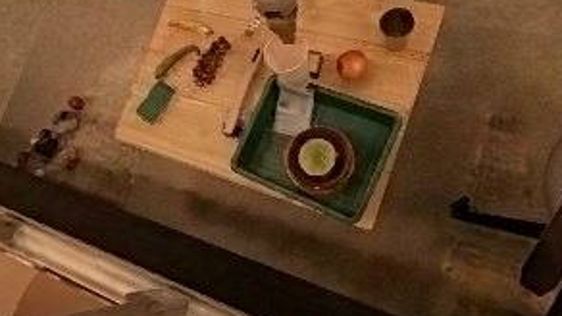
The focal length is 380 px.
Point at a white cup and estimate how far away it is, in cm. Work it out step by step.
Position in the image: (291, 72)
Endpoints: (271, 38), (309, 76)
Apparent size = √((309 - 271)² + (76 - 38)²) = 54 px
Real size ≈ 11.6 cm
Distance from the camera = focal length × real size / apparent size = 380 × 11.6 / 54 = 81.6 cm
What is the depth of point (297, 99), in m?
0.962
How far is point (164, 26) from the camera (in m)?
1.180
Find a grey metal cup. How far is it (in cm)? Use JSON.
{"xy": [389, 22], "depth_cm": 91.7}
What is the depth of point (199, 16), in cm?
115.0
